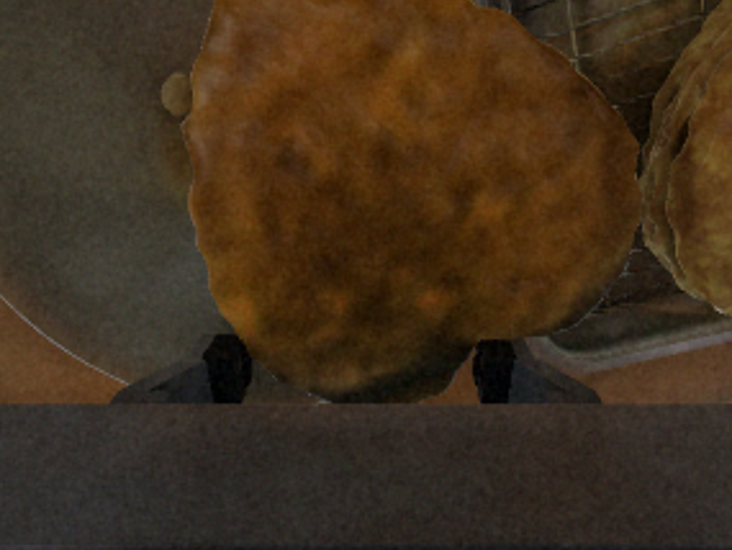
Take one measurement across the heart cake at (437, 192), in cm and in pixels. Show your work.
True span ≈ 12.2 cm
Edge pixels: (192, 182), (641, 201)
Apparent span = √((641 − 192)² + (201 − 182)²) = 449 px
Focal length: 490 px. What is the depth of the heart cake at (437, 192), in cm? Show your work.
Distance from the camera = focal length × true span / apparent span = 490 × 12.2 / 449 = 13.3 cm
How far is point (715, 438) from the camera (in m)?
0.101
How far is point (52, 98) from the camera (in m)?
0.194
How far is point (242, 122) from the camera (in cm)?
12.4
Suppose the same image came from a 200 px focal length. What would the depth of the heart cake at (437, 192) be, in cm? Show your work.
Distance from the camera = focal length × true span / apparent span = 200 × 12.2 / 449 = 5.4 cm
